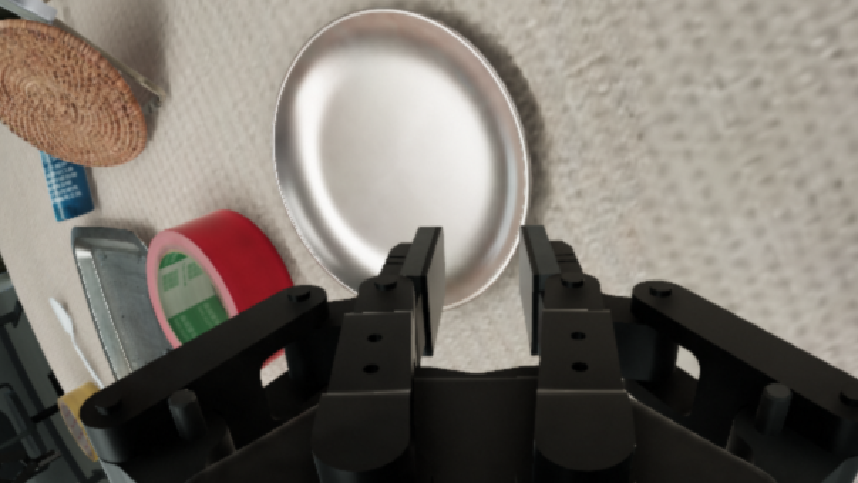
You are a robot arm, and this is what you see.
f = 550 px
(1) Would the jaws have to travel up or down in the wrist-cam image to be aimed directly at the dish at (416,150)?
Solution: Up
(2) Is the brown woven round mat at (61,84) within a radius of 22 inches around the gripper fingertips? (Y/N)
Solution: Y
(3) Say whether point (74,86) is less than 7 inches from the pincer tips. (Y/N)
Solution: N
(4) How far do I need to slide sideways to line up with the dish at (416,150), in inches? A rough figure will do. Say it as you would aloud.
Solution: Left by one inch
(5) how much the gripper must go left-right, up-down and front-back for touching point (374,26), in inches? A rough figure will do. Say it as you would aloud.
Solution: Left by two inches, then up by three inches, then forward by four inches
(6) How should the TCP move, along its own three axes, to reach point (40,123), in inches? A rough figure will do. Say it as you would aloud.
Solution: Left by thirteen inches, then up by one inch, then forward by seven inches
